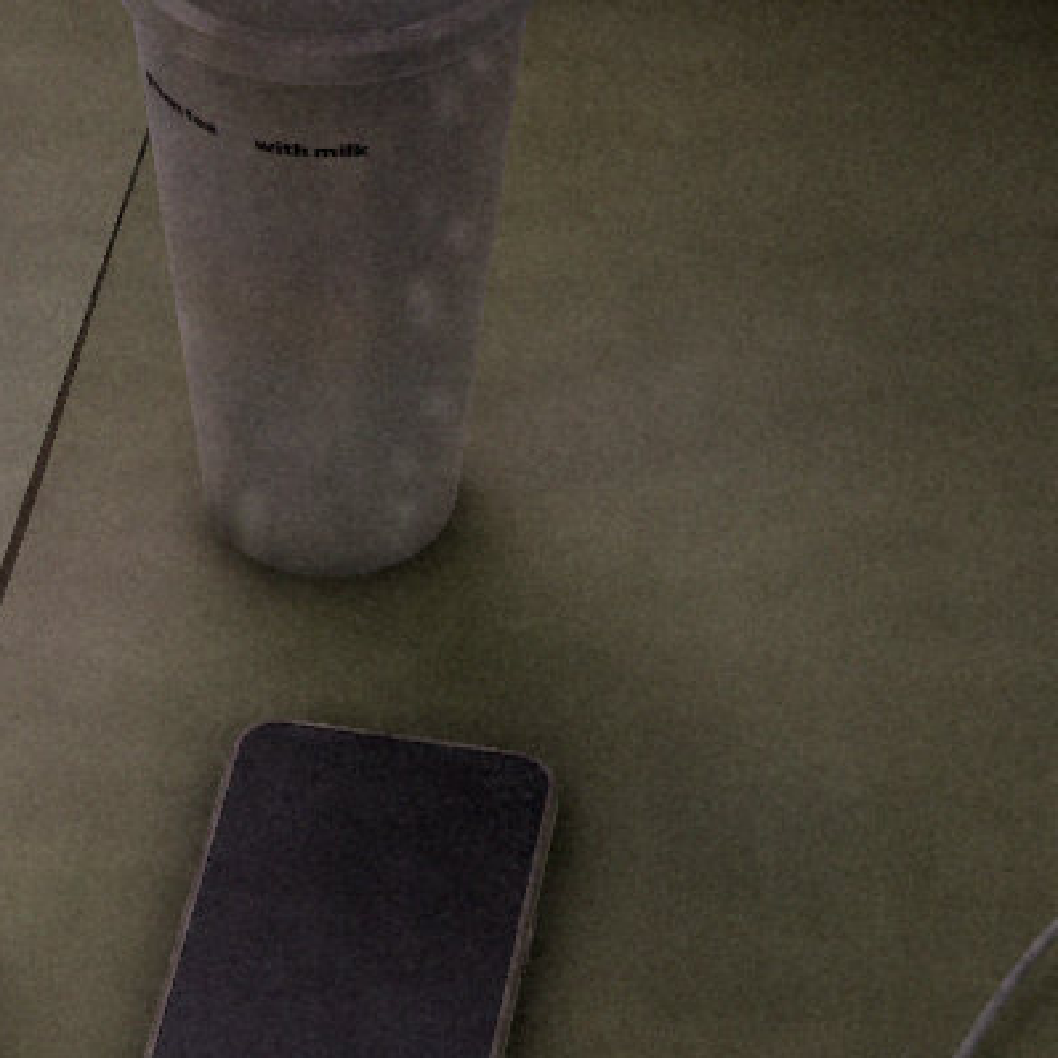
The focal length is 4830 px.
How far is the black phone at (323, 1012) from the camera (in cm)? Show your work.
Real size ≈ 7.2 cm
Endpoints: (167, 977), (504, 1054)
Apparent size = √((504 − 167)² + (1054 − 977)²) = 346 px
Distance = focal length × real size ÷ apparent size = 4830 × 7.2 ÷ 346 = 100.5 cm
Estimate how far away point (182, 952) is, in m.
1.01
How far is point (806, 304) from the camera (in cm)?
115.7
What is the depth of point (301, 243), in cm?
101.5
